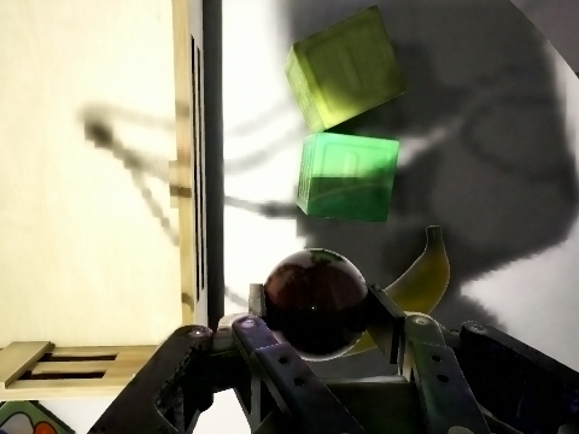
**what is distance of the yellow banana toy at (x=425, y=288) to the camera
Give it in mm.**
246

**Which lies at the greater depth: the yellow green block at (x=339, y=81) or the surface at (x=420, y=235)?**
surface at (x=420, y=235)

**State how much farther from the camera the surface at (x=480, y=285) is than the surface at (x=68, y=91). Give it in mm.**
73

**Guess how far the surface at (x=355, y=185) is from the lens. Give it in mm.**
202

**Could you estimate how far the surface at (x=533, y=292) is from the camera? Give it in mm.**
295

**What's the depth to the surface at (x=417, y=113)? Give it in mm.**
253

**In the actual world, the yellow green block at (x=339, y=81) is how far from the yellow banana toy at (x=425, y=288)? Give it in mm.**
165

